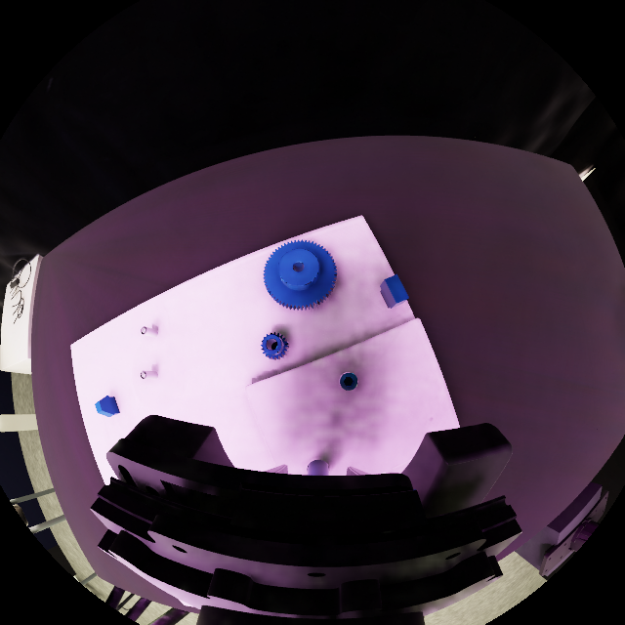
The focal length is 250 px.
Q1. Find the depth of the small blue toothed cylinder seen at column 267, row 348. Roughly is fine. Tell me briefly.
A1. Roughly 7 inches.

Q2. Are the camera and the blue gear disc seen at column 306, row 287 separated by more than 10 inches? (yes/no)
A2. No

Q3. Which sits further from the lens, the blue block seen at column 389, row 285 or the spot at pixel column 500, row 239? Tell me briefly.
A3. Probably the spot at pixel column 500, row 239.

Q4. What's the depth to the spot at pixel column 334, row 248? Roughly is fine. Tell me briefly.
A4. Looks like 9 inches.

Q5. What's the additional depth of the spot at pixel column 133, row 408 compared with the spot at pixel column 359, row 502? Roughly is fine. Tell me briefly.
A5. Roughly 6 inches.

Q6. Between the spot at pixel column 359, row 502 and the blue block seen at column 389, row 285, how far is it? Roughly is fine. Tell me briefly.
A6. 7 inches

